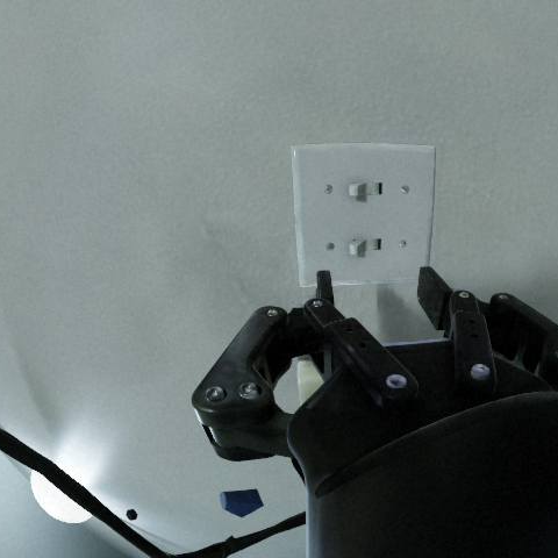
Query: how much sideways and how much vertical for the gripper to target the light switch plate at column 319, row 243
(in cm) A rough figure will do.
Result: 3 to the left, 0 up
Query: gripper pushed 4.9 cm where it points... still short of the light switch plate? Yes or no?
Result: Yes.
Query: In the tool frame, what's the up/down move from the current aim to the surface at column 83, row 165 in cm? A rough figure will do.
Result: 9 up
Query: Robot, how far are your fingertips from the surface at column 48, row 341 in cm? A rough figure will do. Number only.
Result: 43
Query: Check: the surface at column 83, row 165 lies to the left of the end effector? Yes or no?
Result: Yes.
Query: How much further along its pointing direction must the tool tip go to reach the level of the surface at column 83, row 165 in cm? A rough figure will do. Number only.
Result: 8
